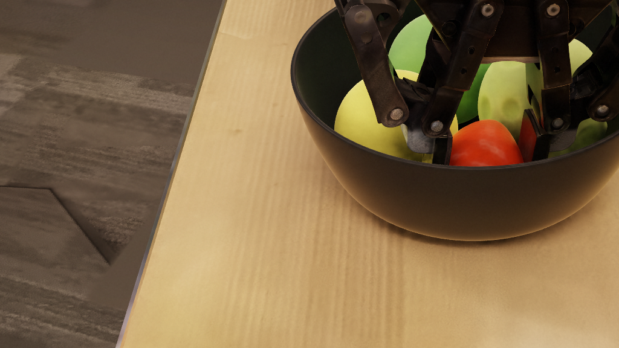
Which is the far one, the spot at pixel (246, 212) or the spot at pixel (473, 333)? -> spot at pixel (246, 212)
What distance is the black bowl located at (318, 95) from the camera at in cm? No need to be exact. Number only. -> 50
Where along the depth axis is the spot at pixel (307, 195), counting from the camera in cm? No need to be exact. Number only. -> 50
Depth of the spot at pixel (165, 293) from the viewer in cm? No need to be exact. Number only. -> 45
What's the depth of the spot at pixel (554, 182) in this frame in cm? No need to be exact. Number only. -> 41
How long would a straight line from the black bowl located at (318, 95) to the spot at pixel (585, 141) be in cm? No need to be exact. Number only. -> 13
